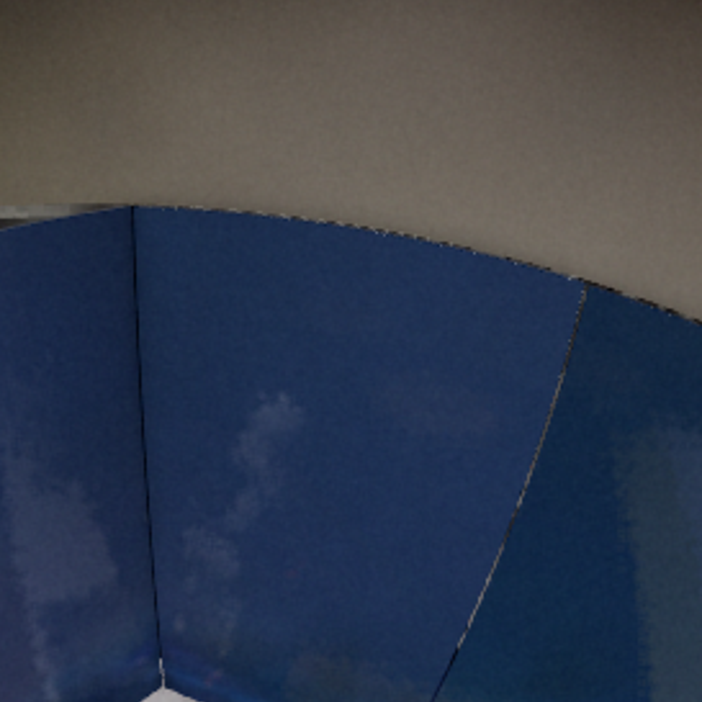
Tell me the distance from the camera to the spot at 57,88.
~58.3 cm.
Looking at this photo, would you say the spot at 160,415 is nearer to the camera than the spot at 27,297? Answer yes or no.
No.
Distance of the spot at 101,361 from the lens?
~61.7 cm.
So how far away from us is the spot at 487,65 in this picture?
~49.0 cm.
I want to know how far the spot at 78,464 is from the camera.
~62.3 cm.
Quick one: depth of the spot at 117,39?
~55.0 cm.
